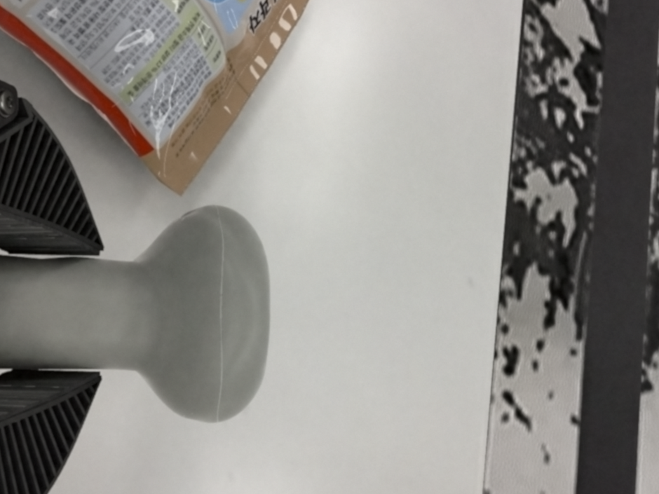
Q1. The surface at (455, 36) is how far from the camera in inches? Return JSON.
A1. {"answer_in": 21.1}

Q2. Depth of the surface at (496, 159) from the viewer in inches? Return JSON.
A2. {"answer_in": 22.0}

Q3. For this image, is the grey handheld barcode scanner @ (202, 269) less than 5 in away from the camera? Return JSON.
A3. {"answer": false}

